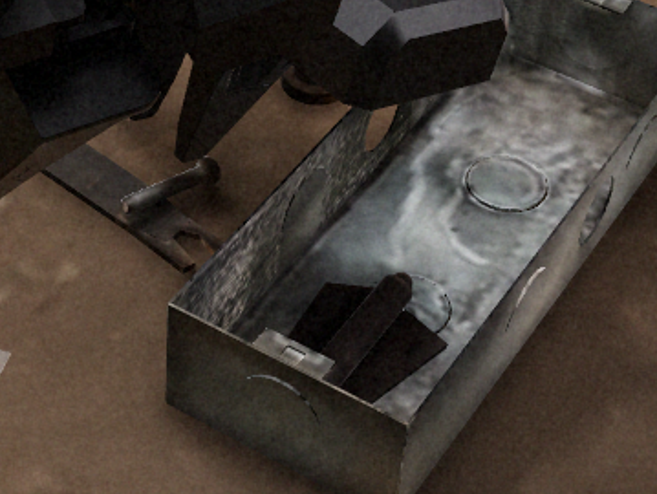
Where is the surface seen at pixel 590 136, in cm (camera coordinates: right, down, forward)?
(9.3, -3.9, 67.0)

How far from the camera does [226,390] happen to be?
0.548 metres

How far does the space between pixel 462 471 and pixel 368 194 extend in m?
0.119

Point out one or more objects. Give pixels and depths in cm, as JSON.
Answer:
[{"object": "thick metal bolt", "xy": [145, 196], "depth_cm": 61.8}, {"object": "open grey metal box", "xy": [377, 209], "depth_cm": 63.5}]

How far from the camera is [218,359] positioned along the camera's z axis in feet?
1.775

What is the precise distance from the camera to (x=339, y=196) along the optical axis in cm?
62.9

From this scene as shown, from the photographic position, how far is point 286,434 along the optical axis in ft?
1.790

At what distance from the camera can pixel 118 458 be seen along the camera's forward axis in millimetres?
553

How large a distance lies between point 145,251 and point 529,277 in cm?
13.1

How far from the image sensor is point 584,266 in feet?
2.053

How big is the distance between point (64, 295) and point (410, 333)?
11.2 centimetres

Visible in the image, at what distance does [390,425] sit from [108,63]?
0.179 metres

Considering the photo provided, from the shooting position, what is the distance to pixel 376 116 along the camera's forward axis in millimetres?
672

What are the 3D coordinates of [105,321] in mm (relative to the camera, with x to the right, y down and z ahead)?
(-71, 24, 592)

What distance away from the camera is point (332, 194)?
0.622 metres
